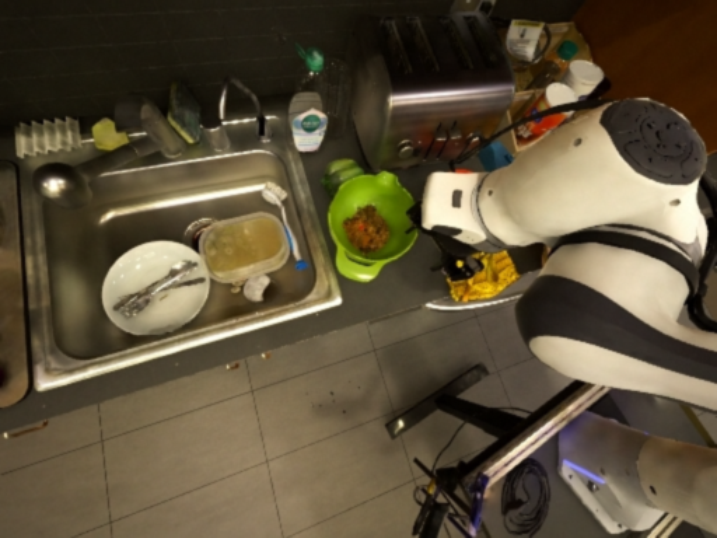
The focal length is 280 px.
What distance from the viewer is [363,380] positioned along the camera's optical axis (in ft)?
4.548

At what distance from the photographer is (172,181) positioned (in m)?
0.672

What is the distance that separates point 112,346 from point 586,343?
0.818m

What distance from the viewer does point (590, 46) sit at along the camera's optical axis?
2.437 feet

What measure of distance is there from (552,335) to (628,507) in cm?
57.8

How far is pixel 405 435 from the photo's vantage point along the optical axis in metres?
1.352

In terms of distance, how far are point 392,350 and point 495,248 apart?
120.7cm

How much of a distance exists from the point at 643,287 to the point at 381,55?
0.540 m

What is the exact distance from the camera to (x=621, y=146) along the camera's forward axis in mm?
181

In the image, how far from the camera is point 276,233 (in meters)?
0.713

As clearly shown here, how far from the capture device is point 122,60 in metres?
0.545

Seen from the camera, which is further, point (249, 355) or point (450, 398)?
point (450, 398)

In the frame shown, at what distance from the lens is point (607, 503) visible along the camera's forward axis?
1.803ft

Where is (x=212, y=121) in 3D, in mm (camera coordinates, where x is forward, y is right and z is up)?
(594, -306, 309)

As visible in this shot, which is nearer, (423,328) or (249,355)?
(249,355)

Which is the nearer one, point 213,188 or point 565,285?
point 565,285

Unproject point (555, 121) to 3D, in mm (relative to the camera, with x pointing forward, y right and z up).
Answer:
(617, 427, 321)
